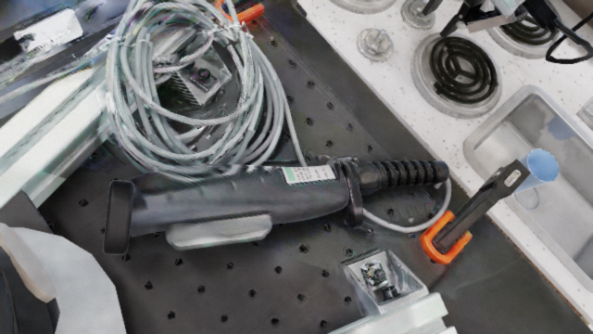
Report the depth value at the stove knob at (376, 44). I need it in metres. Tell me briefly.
Estimated at 0.586 m.
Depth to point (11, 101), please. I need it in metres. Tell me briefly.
0.341 m, roughly.
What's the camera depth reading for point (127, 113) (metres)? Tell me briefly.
0.289 m from the camera.
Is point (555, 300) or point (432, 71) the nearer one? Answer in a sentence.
I'd say point (555, 300).
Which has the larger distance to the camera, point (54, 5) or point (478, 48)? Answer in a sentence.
Point (478, 48) is deeper.
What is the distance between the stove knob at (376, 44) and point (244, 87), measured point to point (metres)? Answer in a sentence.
The distance is about 0.310 m.
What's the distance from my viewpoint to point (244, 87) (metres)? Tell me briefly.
About 0.332 m.
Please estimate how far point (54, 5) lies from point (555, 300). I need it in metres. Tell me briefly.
About 0.491 m, straight-line.
